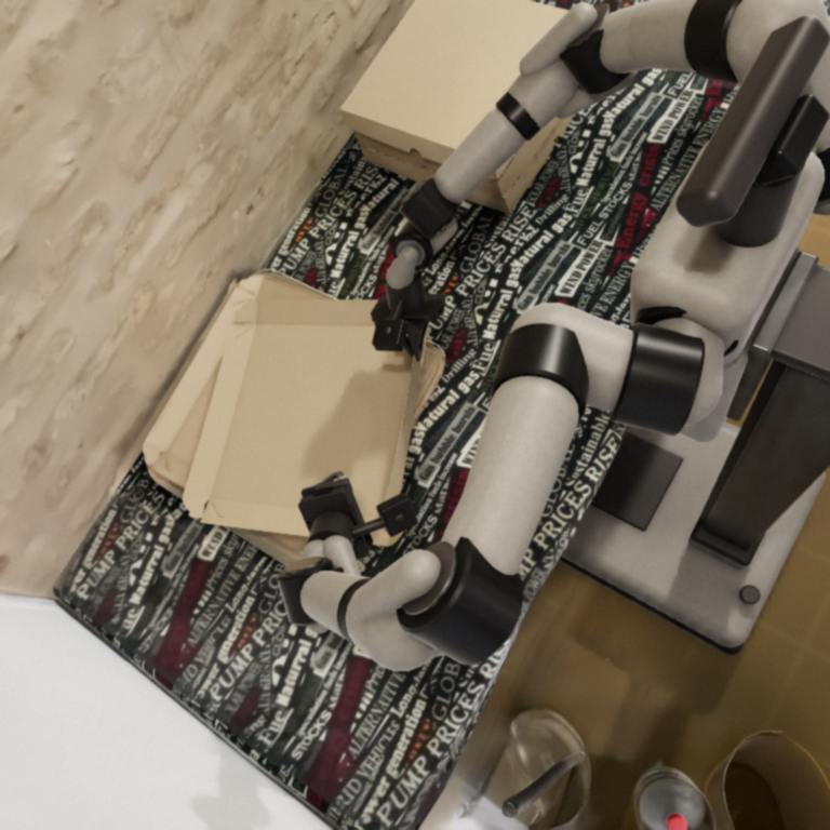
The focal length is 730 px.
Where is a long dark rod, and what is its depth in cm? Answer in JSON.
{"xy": [564, 752], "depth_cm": 174.3}
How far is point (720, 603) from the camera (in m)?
1.603
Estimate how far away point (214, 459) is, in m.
1.227
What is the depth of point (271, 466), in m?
1.195
